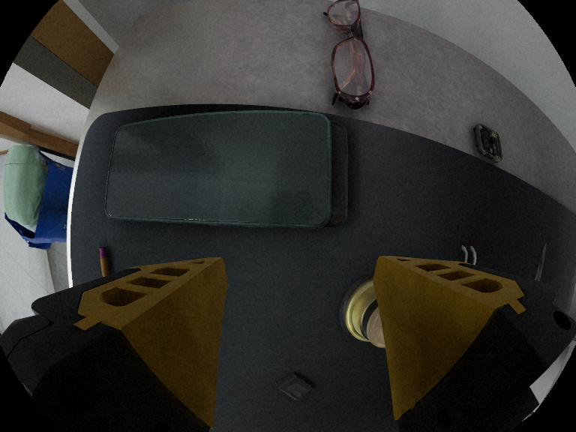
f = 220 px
Operator: How far away does the red framed eyeglasses at (349, 64) sit from the point where this was shot, in cm? Leave out the unit.
Robot: 13.7
Operator: How much distance separates the camera from the green rectangular slab at (208, 151), in cm? Leave out the unit.
Robot: 13.4
Operator: In terms of depth, which comes first from the camera: point (313, 115) or point (126, 73)?
Robot: point (313, 115)
Operator: So how far away from us is the small dark grey battery at (296, 388) in this picture, in cm? Leave out the unit.
Robot: 14.3
